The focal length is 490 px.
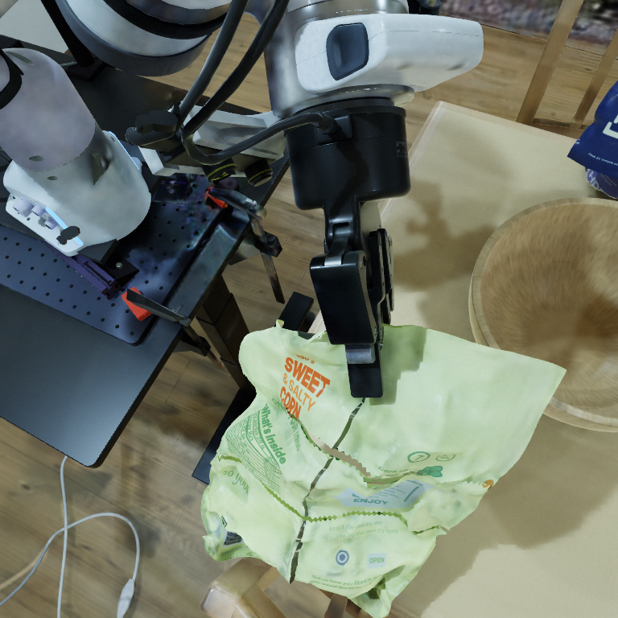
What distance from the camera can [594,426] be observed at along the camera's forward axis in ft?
1.600

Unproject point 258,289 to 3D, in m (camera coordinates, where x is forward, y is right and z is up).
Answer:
(1.611, -0.167, 0.065)

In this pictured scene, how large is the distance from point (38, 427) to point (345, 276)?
1.815 ft

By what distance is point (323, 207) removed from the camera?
0.283 metres

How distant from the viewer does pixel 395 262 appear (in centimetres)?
71.7

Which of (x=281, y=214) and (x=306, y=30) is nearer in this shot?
(x=306, y=30)

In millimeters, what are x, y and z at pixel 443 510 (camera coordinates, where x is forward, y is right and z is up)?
(383, 106, -159)

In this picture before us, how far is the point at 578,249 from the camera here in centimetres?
63.5

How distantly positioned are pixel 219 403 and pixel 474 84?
5.176 ft

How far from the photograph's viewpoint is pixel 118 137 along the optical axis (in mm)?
847

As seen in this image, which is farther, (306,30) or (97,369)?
(97,369)

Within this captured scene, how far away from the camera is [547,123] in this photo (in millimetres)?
1111

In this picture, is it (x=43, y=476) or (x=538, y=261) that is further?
(x=43, y=476)

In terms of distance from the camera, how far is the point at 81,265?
69.8cm

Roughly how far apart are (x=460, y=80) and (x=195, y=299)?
173.0 centimetres

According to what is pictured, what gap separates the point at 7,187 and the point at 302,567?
63.5 cm

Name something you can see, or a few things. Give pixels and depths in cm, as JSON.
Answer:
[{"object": "chair", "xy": [606, 62], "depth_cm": 96.8}]

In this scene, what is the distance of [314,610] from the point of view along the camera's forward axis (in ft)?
3.946
